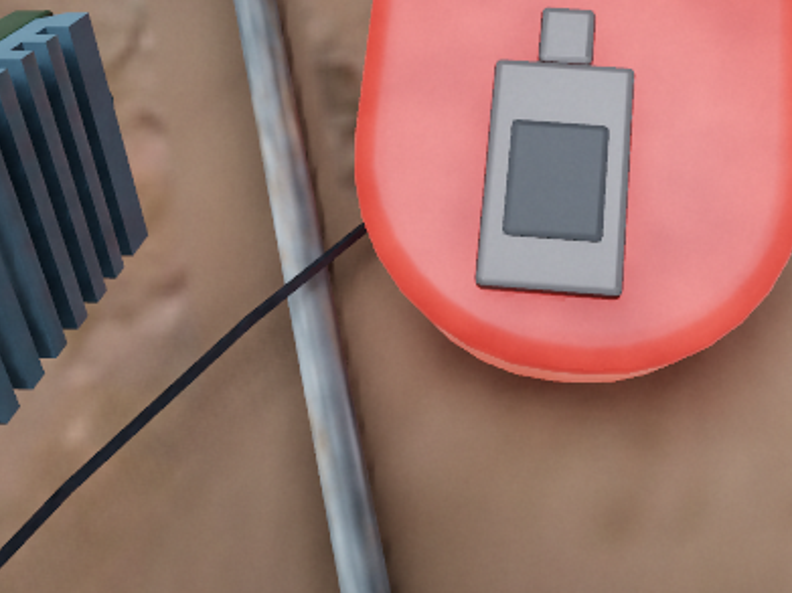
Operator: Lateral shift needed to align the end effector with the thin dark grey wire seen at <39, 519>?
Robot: Left by 7.2cm.
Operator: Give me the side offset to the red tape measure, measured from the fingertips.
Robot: Right by 0.5cm.
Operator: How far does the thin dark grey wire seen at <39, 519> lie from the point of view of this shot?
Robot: ~12.8cm.
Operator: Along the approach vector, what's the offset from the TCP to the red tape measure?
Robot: ~2.9cm.
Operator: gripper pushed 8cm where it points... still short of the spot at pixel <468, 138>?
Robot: Nope.
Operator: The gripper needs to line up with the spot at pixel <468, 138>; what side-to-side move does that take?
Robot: Left by 1.1cm.
